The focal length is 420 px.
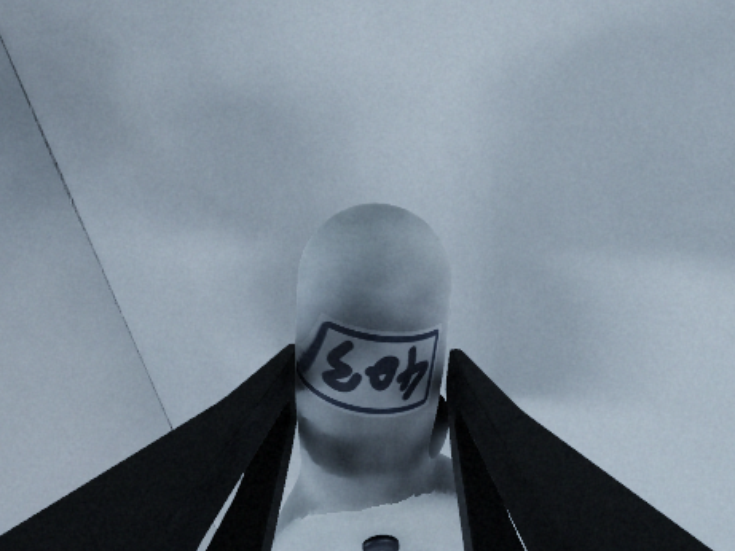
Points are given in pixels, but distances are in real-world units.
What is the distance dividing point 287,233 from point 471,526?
0.430 feet

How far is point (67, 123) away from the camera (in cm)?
20.6

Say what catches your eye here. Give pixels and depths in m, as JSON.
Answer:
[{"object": "white game controller", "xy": [383, 489], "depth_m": 0.106}]

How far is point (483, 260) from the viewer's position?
0.16m

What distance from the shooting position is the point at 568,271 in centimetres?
14.6

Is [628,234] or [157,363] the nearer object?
[628,234]

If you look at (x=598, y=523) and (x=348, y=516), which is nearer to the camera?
(x=598, y=523)

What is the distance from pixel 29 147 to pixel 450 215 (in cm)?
21.8

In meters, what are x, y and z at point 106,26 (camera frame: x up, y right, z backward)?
(0.107, -0.112, -0.171)

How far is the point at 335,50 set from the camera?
13.9 cm

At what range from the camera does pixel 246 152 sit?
0.570ft

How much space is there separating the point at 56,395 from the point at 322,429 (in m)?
0.21

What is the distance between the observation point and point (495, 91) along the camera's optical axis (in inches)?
5.00

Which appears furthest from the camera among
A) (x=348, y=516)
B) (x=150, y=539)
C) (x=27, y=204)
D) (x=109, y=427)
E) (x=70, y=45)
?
(x=109, y=427)

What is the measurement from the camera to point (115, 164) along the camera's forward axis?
20.7 centimetres

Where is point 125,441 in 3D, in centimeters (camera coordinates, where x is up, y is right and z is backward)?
(-10.3, -15.2, -27.4)

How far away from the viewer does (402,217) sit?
0.09m

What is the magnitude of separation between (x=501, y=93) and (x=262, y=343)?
0.17m
